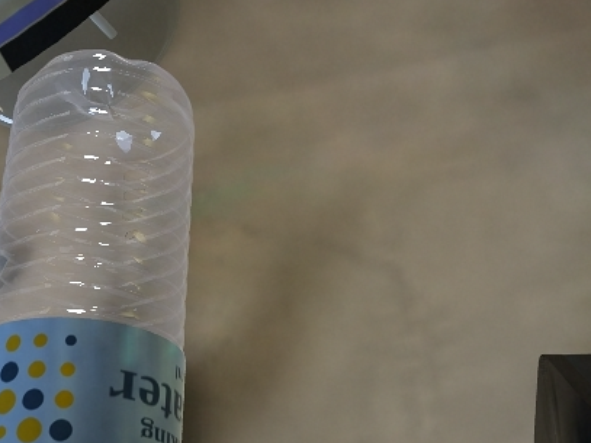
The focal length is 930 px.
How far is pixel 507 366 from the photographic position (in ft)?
0.918

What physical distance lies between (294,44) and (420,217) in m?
0.089

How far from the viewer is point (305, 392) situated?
0.947ft

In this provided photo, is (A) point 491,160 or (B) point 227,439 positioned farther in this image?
(A) point 491,160

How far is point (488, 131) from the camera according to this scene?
318mm

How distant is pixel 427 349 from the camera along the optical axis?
0.287 m

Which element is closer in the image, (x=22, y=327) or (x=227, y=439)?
(x=22, y=327)

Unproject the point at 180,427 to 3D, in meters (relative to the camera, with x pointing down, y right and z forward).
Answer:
(0.058, -0.032, 0.264)

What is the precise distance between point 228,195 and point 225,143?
0.022 m

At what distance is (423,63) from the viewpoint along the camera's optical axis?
33.6 cm

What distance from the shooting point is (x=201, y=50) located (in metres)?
0.360

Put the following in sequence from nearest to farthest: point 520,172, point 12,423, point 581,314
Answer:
1. point 12,423
2. point 581,314
3. point 520,172

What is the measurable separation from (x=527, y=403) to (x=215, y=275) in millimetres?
109

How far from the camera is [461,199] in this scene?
0.308 metres

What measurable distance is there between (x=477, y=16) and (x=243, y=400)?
0.162 meters

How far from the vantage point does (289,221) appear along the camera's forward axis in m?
0.318

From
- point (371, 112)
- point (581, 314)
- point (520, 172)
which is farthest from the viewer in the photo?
point (371, 112)

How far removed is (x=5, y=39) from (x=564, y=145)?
18.6 centimetres

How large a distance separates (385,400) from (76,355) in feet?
0.312

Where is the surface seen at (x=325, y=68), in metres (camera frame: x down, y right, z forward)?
(-0.056, 0.011, 0.344)

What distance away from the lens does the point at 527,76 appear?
0.325m

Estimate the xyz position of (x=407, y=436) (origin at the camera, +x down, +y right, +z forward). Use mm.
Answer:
(64, 33, 276)

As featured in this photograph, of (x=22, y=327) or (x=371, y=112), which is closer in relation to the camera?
(x=22, y=327)
